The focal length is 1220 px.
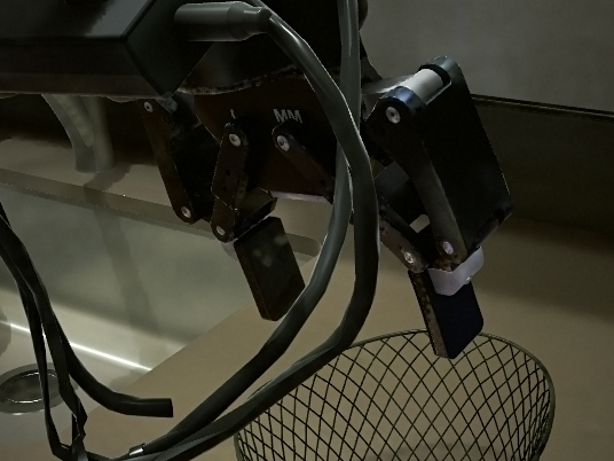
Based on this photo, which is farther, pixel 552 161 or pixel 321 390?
pixel 552 161

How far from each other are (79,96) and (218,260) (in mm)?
248

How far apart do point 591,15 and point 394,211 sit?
73.0 centimetres

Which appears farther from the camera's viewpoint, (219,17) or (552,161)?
(552,161)

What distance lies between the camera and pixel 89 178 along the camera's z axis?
1.370 meters

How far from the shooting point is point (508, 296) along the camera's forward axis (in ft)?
3.384

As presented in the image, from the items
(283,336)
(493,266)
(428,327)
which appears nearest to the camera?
(283,336)

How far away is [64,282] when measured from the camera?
4.746 feet

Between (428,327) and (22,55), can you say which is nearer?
(22,55)

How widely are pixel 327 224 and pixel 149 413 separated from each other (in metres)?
0.870

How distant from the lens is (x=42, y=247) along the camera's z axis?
144.5 centimetres

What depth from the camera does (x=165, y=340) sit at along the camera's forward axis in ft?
4.512

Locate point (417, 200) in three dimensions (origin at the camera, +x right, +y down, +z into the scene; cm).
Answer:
(3.8, -1.0, 41.8)

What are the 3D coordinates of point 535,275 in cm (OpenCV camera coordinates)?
(19.9, 3.9, 106.1)

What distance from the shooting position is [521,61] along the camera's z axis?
1.135 m

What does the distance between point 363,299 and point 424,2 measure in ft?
3.030

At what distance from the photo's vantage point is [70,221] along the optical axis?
1395 mm

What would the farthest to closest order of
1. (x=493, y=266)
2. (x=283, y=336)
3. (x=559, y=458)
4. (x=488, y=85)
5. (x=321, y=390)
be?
1. (x=488, y=85)
2. (x=493, y=266)
3. (x=321, y=390)
4. (x=559, y=458)
5. (x=283, y=336)

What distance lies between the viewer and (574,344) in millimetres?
950

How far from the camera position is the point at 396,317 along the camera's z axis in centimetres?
101.7

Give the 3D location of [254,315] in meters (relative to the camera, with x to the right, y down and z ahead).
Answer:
(-0.044, 0.073, 1.041)

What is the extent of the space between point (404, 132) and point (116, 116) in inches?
44.24

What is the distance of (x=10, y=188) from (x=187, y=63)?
117.8 cm
